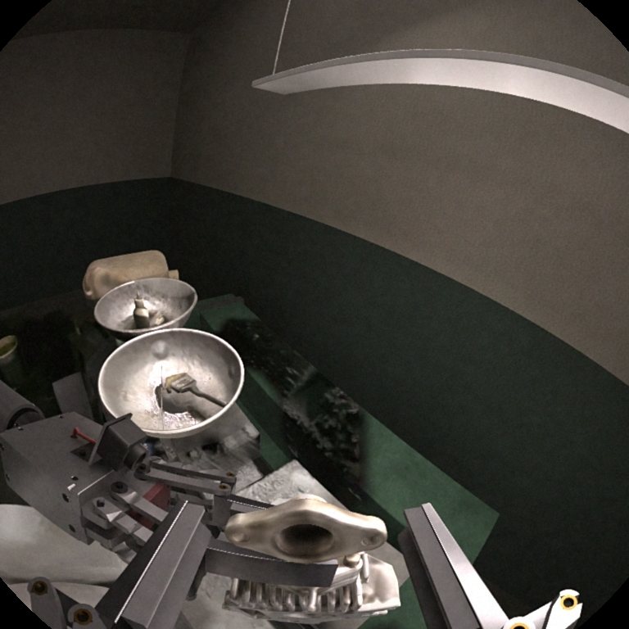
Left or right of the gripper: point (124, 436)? left
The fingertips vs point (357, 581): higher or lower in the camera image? higher
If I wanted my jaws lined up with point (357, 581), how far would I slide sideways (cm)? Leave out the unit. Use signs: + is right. 3
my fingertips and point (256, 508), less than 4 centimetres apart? no
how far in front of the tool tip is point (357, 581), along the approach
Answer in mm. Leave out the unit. 11
